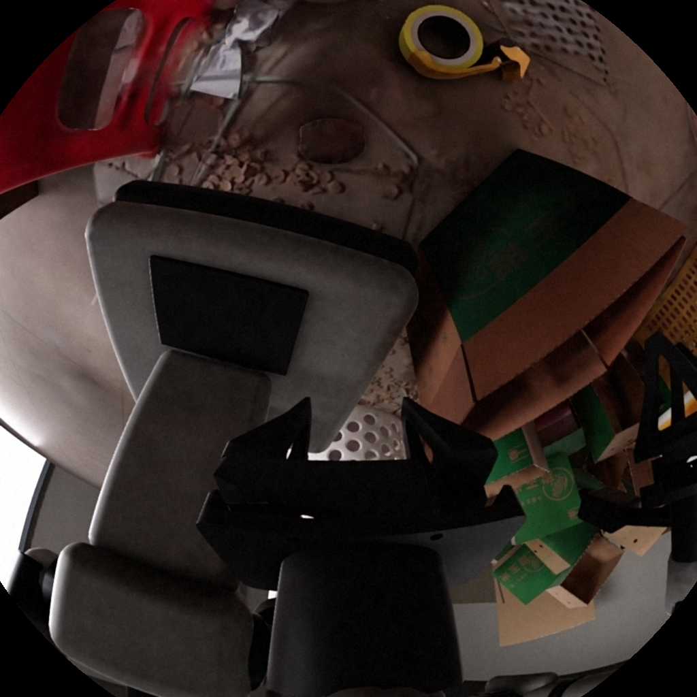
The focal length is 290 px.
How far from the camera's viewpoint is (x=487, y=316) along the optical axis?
11.07 inches

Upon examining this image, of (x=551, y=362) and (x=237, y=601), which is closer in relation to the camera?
(x=237, y=601)

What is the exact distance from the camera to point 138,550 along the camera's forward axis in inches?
6.79

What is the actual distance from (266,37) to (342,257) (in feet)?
1.174

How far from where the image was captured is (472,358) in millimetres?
271

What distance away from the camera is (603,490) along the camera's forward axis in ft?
0.491

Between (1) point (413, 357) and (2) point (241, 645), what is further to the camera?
(1) point (413, 357)

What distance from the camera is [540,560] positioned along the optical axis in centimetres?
80.8

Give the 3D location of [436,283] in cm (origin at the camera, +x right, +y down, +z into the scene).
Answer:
(12.4, -9.2, 38.8)

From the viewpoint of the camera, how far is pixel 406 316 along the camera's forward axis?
0.346 m

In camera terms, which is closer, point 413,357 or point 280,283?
point 280,283

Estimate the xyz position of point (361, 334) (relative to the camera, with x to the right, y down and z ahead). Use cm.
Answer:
(1.6, -1.7, 35.8)

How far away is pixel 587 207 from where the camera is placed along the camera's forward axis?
20.3cm

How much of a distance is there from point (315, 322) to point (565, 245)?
295 millimetres

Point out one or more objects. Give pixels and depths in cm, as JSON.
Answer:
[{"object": "yellow tape dispenser", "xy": [469, 64], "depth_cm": 22.0}, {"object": "crumpled white scrap", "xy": [222, 69], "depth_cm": 25.4}]

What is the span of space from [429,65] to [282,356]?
43.9cm

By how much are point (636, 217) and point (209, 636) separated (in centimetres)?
50.8

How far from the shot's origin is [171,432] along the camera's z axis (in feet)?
0.884
